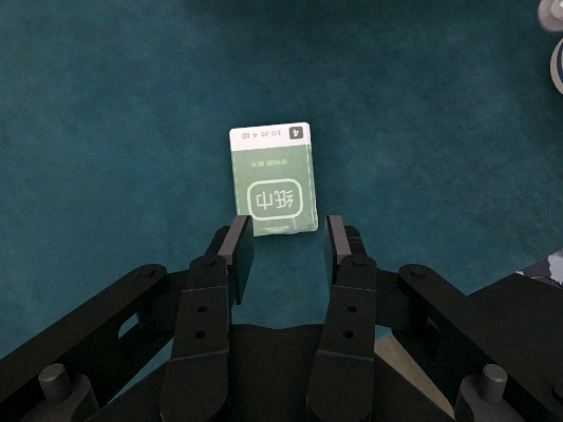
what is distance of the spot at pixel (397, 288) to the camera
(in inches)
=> approximately 4.4 inches
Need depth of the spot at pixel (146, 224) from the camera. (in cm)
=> approximately 26.5 centimeters
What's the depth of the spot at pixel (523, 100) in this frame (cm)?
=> approximately 23.8 centimeters
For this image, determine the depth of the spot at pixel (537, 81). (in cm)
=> approximately 23.7 centimeters
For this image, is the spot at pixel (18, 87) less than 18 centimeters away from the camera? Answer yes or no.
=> no
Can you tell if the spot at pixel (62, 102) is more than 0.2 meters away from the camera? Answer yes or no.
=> yes
